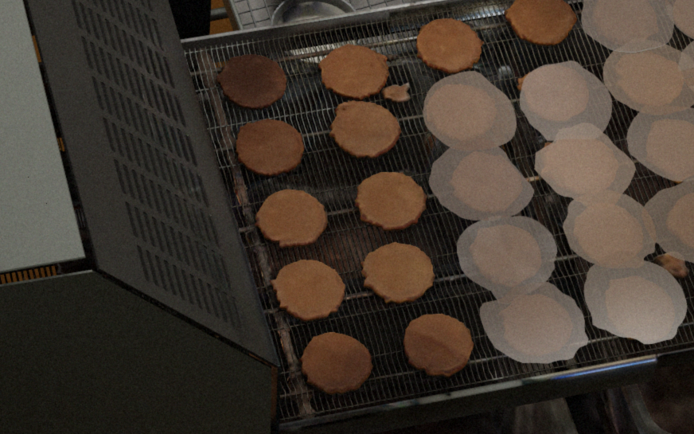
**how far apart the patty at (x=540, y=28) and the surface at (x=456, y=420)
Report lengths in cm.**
about 56 centimetres

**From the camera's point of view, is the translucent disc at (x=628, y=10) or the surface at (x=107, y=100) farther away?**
the translucent disc at (x=628, y=10)

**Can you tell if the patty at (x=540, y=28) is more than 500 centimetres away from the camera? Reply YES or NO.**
NO

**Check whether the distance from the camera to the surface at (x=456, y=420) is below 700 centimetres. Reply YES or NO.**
YES

